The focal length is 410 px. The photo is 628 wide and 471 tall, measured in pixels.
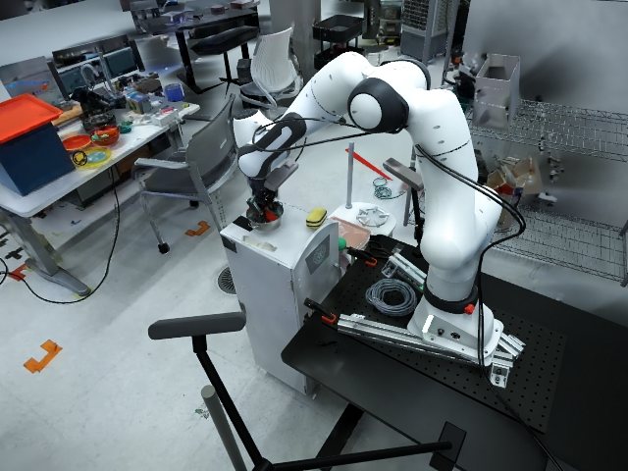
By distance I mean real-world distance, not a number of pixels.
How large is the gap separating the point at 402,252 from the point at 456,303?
1.425 ft

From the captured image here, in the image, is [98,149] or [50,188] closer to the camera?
[50,188]

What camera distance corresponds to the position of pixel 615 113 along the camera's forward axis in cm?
210.2

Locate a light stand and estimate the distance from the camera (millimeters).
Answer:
(235, 457), 821 millimeters

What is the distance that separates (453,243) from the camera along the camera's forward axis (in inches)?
31.78

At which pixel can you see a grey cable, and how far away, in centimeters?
(405,287), 125.4 centimeters

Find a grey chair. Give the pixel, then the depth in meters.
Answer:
[194, 171], 2.054 meters

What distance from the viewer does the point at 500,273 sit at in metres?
2.28

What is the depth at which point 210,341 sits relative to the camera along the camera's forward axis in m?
2.03

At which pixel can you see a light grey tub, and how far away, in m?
(496, 103), 1.954 m

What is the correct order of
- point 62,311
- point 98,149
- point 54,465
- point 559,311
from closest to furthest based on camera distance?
1. point 559,311
2. point 54,465
3. point 62,311
4. point 98,149

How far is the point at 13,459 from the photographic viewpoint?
1646mm

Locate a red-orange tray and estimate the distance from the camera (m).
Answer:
[17, 114], 2.212 m

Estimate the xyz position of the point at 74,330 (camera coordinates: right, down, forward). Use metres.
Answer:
(-1.252, 0.494, 2.121)

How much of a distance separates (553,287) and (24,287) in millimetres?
2992

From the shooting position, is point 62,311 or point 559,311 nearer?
point 559,311

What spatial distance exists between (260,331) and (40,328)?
134.3 centimetres

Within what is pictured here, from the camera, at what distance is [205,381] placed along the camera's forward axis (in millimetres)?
1867

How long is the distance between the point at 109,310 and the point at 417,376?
1.80m

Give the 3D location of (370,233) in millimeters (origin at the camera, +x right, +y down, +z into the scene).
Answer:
(250, -11, 1802)

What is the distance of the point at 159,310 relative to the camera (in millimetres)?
2194

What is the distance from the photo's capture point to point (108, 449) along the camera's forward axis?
5.437 ft
